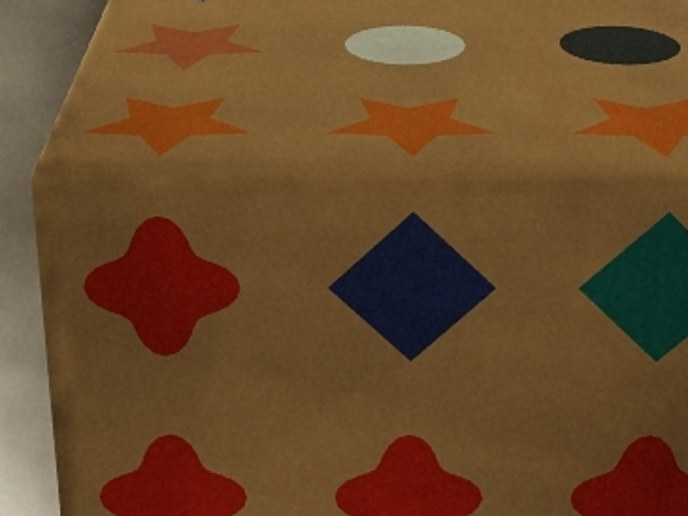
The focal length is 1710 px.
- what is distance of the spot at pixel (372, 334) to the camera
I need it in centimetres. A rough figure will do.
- I'd say 13 cm.
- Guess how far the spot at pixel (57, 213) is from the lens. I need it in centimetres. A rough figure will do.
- It's roughly 13 cm from the lens.
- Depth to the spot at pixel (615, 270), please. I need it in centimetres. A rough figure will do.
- 13 cm or so.
